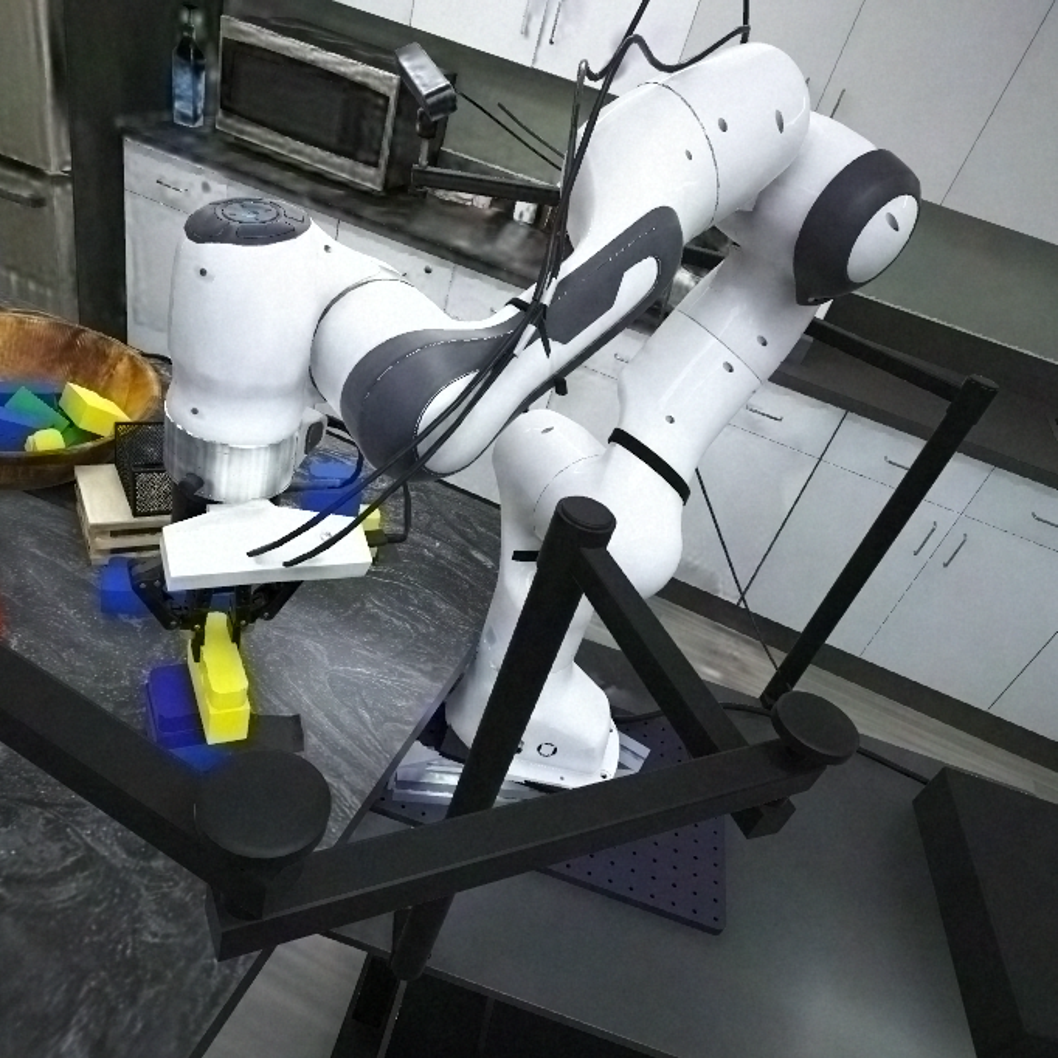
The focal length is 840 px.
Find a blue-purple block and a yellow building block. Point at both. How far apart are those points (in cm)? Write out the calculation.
Blue-purple block: pixel (177, 688), depth ≈ 72.0 cm
Yellow building block: pixel (219, 722), depth ≈ 67.0 cm
Gap across the image ≈ 5.5 cm
Depth gap = 72.0 - 67.0 = 5.0 cm
Straight-line distance = sqrt(gap across the image^2 + depth gap^2) = sqrt(5.5^2 + 5.0^2) = 7.4 cm
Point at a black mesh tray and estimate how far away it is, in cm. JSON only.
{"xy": [129, 470], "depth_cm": 89.2}
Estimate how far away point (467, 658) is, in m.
0.985
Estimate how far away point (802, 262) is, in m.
0.659
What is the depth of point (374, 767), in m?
0.804
